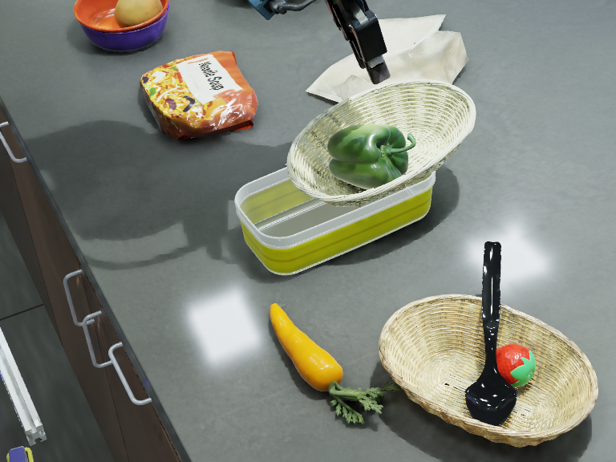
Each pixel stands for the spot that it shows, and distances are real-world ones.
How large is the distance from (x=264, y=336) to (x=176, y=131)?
38.1 centimetres

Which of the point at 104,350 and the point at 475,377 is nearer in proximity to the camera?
the point at 475,377

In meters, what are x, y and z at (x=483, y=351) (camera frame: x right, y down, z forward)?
(0.185, 0.128, 1.269)

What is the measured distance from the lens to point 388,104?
145.7cm

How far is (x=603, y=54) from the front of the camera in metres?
1.681

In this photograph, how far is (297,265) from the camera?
137.5 cm

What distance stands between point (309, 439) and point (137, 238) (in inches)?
14.79

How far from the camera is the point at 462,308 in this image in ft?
4.176

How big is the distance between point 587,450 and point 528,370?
3.82 inches

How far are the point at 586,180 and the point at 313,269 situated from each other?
0.366 meters

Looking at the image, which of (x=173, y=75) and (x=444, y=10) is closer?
(x=173, y=75)

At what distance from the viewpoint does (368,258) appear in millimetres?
1402

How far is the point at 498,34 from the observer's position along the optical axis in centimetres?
173.5

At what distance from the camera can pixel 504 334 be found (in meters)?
1.261

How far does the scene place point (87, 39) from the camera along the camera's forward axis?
1786 millimetres

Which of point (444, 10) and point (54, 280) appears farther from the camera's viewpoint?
point (54, 280)

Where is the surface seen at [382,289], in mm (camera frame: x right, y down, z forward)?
(84, 66, 1364)
